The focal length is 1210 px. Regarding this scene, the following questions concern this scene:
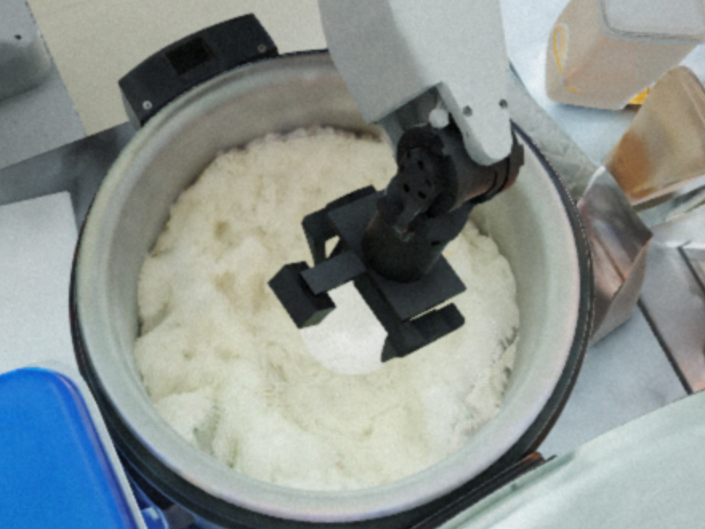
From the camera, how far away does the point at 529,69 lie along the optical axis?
130.8 cm

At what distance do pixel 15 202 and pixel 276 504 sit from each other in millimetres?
560

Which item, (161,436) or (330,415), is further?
(330,415)

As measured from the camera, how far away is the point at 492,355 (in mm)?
954

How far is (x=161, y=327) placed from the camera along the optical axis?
97.3cm

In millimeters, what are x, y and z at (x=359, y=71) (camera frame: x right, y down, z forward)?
(5, -130, 816)

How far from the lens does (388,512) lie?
813 mm

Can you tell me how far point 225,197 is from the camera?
99.5cm

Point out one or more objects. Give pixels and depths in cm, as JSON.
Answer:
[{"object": "pot", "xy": [177, 132], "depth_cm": 91.7}]

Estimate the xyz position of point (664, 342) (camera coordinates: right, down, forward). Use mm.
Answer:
(313, 78, 1204)

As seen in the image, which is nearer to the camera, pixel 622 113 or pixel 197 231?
pixel 197 231

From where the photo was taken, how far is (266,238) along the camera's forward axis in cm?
101.6

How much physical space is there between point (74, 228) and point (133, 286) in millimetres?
284

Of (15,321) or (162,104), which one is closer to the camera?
(162,104)

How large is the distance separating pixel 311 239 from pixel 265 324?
10.2 cm

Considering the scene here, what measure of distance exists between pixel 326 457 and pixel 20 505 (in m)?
0.251

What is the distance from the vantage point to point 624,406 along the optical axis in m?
1.180

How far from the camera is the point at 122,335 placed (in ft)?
2.950
